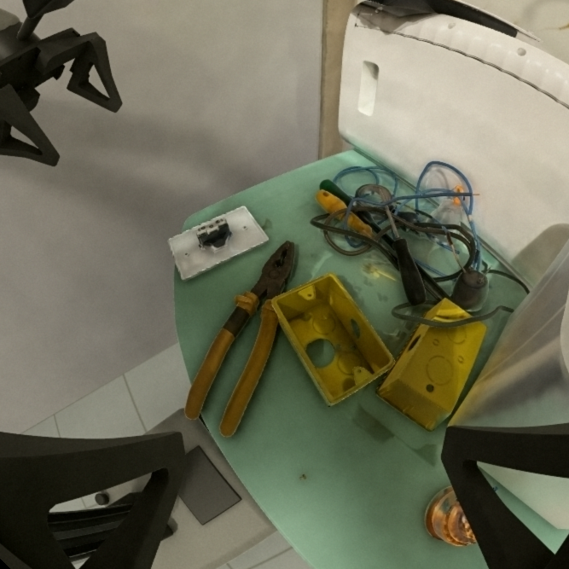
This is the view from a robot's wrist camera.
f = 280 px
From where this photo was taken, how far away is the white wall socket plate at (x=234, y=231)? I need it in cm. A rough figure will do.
36 centimetres
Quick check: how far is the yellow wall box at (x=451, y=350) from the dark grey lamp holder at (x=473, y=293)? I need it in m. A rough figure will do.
0.09 metres
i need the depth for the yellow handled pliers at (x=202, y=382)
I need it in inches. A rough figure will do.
9 inches
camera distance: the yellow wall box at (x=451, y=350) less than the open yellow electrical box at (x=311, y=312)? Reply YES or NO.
YES
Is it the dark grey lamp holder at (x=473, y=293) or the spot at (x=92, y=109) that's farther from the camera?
the spot at (x=92, y=109)
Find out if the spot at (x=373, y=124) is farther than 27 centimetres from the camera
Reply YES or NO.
YES
